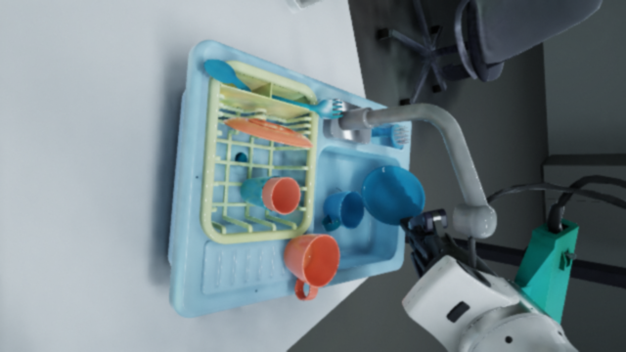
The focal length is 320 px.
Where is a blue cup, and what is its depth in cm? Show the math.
Location: (350, 205)
Opposite edges: (323, 212), (364, 208)
Size in pixels = √((364 - 323)² + (212 - 208)²) = 41 px
Real size ≈ 6.6 cm
Distance = focal length × real size / size in pixels = 320 × 6.6 / 41 = 51.5 cm
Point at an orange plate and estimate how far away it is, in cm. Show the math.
Location: (284, 136)
Opposite edges: (227, 119), (311, 143)
Size in pixels = √((311 - 227)² + (143 - 119)²) = 87 px
Real size ≈ 9.1 cm
Distance = focal length × real size / size in pixels = 320 × 9.1 / 87 = 33.5 cm
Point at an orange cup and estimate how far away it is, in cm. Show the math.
Location: (282, 199)
Opposite edges: (262, 195), (300, 195)
Size in pixels = 300 - 262 = 38 px
Real size ≈ 4.4 cm
Distance = focal length × real size / size in pixels = 320 × 4.4 / 38 = 37.1 cm
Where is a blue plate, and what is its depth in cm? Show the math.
Location: (392, 183)
Opposite edges: (376, 168), (405, 217)
Size in pixels = √((405 - 376)² + (217 - 168)²) = 57 px
Real size ≈ 8.9 cm
Distance = focal length × real size / size in pixels = 320 × 8.9 / 57 = 50.0 cm
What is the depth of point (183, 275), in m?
0.297
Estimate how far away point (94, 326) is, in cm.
33.6
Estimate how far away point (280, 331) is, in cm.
50.3
